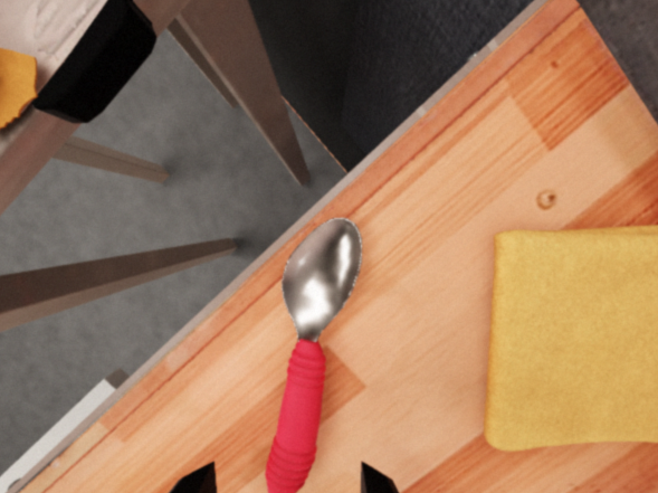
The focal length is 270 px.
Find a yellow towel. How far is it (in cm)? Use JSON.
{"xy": [628, 291], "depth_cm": 11.7}
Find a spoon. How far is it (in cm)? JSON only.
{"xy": [325, 264], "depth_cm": 12.7}
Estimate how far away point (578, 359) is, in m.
0.12
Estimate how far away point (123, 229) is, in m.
0.86
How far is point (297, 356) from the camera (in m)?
0.12
